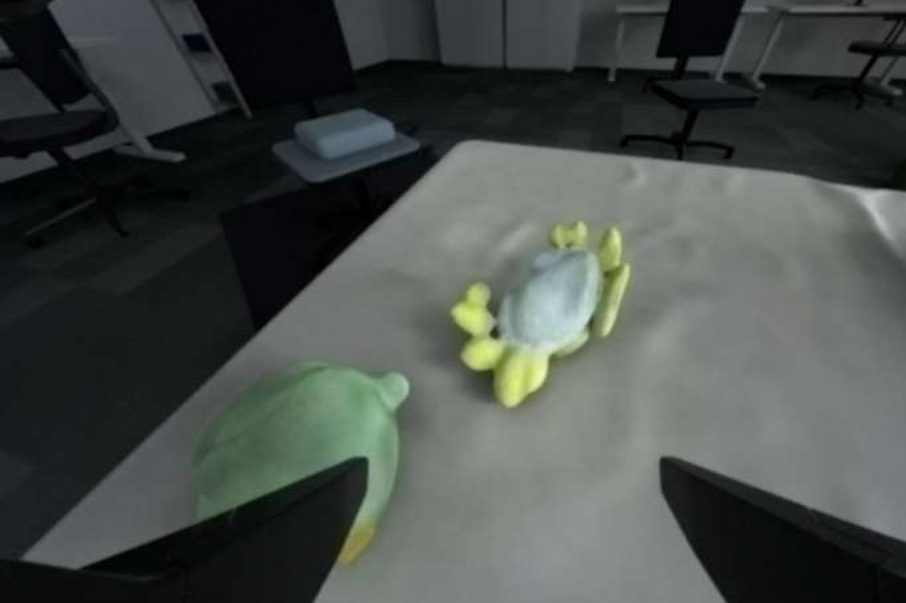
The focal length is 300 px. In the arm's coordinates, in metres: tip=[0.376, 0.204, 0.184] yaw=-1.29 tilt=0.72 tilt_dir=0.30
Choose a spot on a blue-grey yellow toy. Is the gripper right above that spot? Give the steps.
Blue-grey yellow toy: at (545, 306)
Spot straight below the gripper: (510, 525)
Error right in the picture ≈ 0.023 m
Error up in the picture ≈ 0.095 m
Picture right, in the arm's axes = (cos(yaw), sin(yaw)) = (cos(-1.29), sin(-1.29)) = (0.277, -0.961)
Picture up, in the arm's axes = (-sin(yaw), cos(yaw)) = (0.961, 0.277)
Move = error right × picture right + error up × picture up = 0.023 × (0.277, -0.961) + 0.095 × (0.961, 0.277) = (0.098, 0.004) m
Target = tip + move = (0.376, 0.204) + (0.098, 0.004) = (0.474, 0.208) m
Distance to move = √(0.098² + 0.004²) = 0.098 m
Lined up (within 0.02 m)? 0.098 ≥ 0.02, so no
